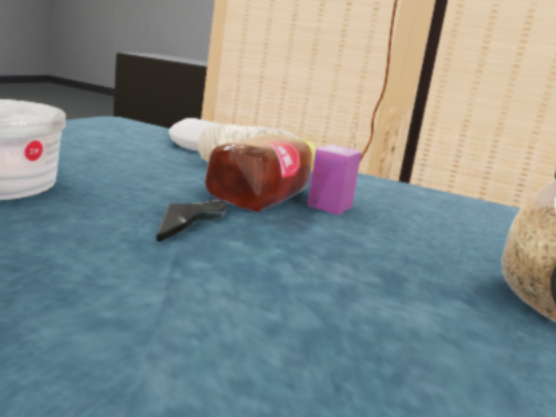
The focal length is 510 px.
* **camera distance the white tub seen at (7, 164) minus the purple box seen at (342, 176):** -70 mm
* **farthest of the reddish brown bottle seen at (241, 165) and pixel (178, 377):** the reddish brown bottle seen at (241, 165)
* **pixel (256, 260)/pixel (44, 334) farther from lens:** pixel (256, 260)
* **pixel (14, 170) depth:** 363 mm
